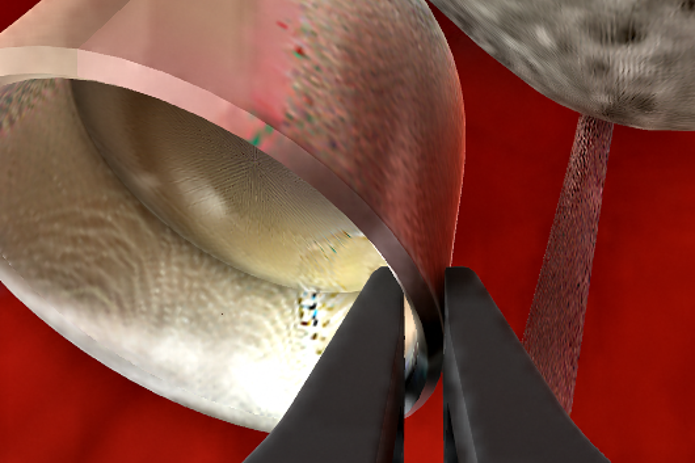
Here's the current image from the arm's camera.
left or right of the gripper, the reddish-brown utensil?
right

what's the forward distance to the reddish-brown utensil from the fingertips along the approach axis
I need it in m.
0.015

